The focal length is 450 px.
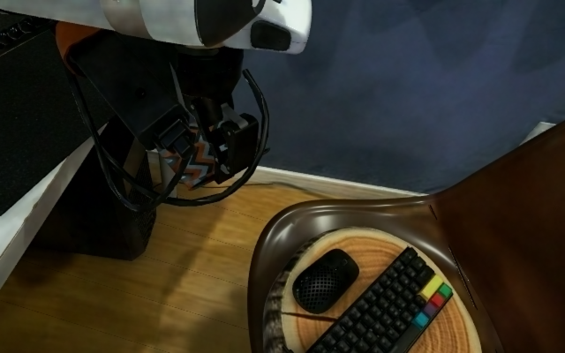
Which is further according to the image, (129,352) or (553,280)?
(129,352)

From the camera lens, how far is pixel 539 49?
1.018 metres

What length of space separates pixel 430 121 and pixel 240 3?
1.100 meters

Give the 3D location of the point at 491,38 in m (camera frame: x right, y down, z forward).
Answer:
(0.471, -0.311, 1.007)

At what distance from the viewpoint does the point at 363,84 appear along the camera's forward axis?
1147 millimetres

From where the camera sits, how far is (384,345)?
63.2 cm

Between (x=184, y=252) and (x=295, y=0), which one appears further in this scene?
(x=184, y=252)

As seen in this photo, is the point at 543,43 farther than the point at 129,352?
No

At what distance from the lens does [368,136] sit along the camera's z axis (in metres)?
1.297

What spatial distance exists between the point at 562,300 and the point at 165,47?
2.363 feet

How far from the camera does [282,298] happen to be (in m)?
0.671

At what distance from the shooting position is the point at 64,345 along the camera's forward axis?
1.100 meters

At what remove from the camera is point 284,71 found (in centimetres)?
113.7

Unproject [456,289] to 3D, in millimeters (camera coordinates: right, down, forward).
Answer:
(329, 212, 842)

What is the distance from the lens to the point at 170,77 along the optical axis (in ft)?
1.008

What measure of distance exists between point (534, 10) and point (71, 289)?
129.2cm

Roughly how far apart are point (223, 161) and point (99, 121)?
247 millimetres
